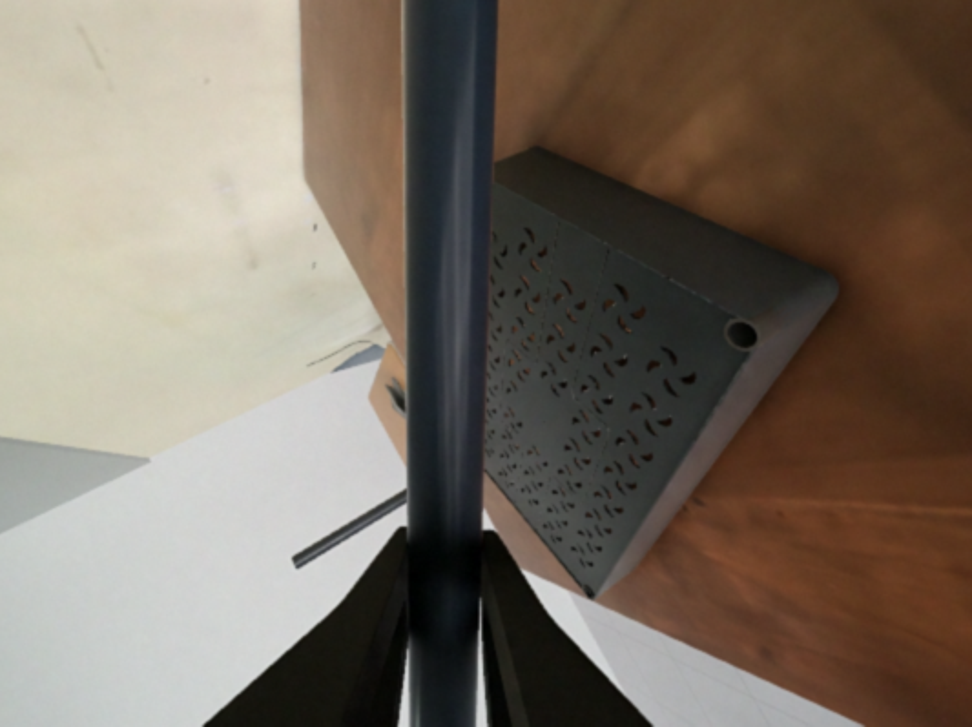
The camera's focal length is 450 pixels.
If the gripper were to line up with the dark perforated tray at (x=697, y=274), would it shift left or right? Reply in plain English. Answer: Relative to the gripper, the dark perforated tray is on the right.
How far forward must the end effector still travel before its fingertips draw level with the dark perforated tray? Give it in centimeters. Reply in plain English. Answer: Ignoring sideways offset, the dark perforated tray is ahead of the fingertips along the gripper's pointing direction by 15.4 cm.
